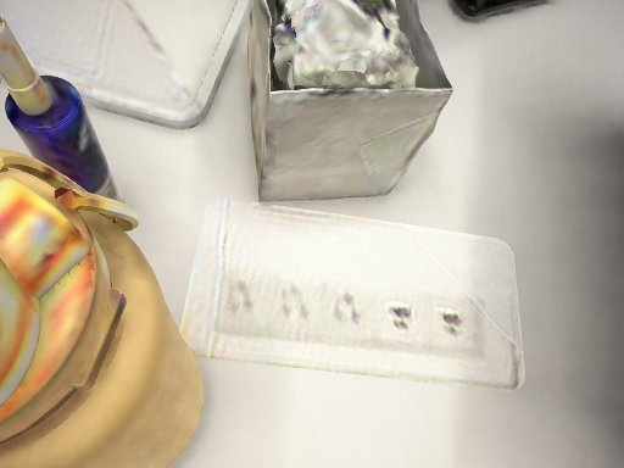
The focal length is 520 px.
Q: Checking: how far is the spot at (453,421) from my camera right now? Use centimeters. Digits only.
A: 35.6
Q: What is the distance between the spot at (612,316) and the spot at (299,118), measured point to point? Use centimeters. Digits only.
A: 29.4
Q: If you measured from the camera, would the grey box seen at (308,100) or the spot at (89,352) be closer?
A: spot at (89,352)
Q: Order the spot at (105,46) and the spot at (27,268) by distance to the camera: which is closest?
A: spot at (27,268)
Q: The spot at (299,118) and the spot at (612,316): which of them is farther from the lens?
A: spot at (612,316)
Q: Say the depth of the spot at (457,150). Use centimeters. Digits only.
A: 45.2
